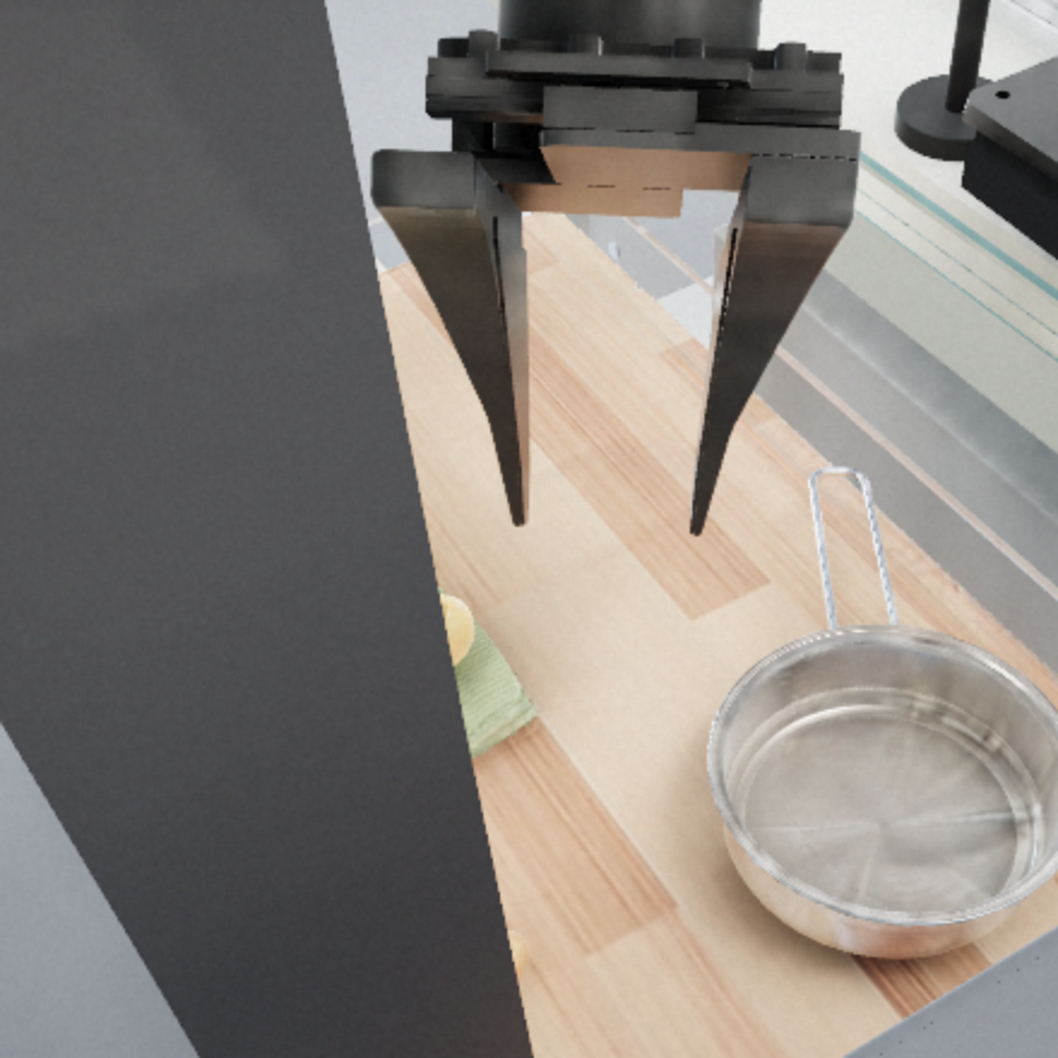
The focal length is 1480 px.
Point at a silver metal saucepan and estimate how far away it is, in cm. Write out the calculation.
Pixel: (823, 753)
Edges: (728, 846), (971, 644)
Size in the image = sqrt((971 - 728)^2 + (846 - 644)^2) = 316 px
Actual size: about 9.1 cm
Depth = focal length * actual size / size in the image = 1480 * 9.1 / 316 = 42.6 cm
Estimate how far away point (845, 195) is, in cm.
27.9
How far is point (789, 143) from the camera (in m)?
0.276
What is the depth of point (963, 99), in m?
0.694
